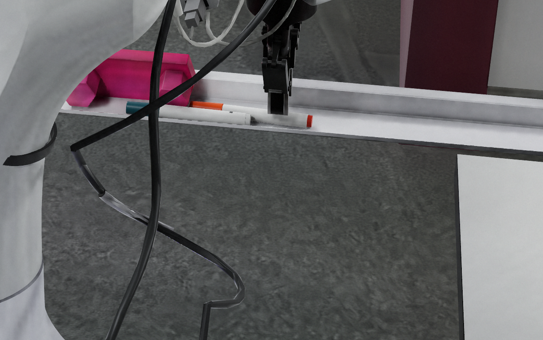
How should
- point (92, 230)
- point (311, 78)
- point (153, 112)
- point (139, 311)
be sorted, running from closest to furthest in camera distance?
point (153, 112) → point (139, 311) → point (92, 230) → point (311, 78)

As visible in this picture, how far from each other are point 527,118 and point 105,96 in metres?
0.471

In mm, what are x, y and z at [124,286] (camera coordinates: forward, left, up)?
(2679, 251, -198)

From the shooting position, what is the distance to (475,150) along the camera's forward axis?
3.247 meters

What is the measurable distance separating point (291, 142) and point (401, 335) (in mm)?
744

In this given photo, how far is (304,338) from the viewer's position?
8.413 feet

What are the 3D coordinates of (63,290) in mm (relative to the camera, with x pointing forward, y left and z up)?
(2655, 351, -203)

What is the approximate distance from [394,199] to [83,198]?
596 mm

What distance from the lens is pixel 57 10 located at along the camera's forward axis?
2.615 feet

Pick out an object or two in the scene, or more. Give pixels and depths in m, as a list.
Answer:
- white marker [206, 112]: 1.700 m
- mobile whiteboard [483, 133]: 1.724 m

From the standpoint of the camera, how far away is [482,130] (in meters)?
1.731

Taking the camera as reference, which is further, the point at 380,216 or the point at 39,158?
the point at 380,216

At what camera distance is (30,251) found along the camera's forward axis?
89.6cm

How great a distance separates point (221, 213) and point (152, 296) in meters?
0.331

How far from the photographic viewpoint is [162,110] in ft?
5.581

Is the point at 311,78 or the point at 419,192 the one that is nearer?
the point at 419,192

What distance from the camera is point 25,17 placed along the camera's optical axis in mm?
796

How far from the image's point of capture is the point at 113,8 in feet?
2.636
